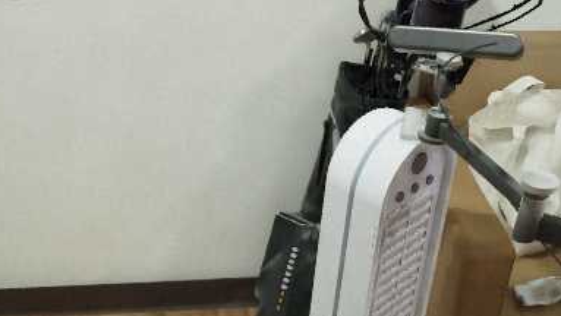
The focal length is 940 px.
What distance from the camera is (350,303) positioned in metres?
1.500

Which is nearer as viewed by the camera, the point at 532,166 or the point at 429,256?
the point at 429,256

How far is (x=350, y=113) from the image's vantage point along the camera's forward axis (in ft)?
7.203

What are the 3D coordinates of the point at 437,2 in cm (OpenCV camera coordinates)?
(22.5, -22.3, 134.8)

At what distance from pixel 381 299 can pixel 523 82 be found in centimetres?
88.2

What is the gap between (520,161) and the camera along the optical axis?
81.99 inches

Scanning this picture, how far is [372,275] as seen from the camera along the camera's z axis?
1457 mm

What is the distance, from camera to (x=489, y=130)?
6.713ft

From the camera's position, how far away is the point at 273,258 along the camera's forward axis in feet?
7.949

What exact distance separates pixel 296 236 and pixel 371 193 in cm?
97.4

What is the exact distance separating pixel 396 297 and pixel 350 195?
0.816 ft

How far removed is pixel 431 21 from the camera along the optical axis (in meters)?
1.363

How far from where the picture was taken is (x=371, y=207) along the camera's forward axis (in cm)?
140.1

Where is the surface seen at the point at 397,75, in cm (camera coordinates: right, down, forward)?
(18.0, -12.7, 144.0)

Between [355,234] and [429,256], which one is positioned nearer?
[355,234]

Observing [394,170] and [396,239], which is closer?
[394,170]

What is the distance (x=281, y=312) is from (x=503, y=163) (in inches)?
27.96
